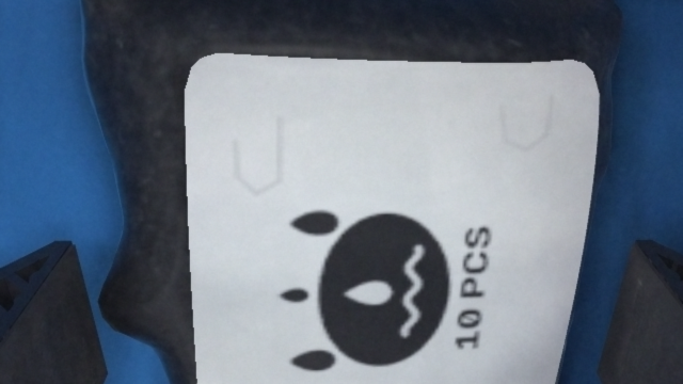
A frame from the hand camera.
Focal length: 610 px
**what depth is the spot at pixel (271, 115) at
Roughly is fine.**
8 centimeters

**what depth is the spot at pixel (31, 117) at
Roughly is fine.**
10 centimeters

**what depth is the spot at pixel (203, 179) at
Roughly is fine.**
8 centimeters

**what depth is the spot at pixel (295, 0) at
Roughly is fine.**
8 centimeters

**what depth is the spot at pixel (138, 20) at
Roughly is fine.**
8 centimeters

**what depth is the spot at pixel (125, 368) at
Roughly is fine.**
12 centimeters

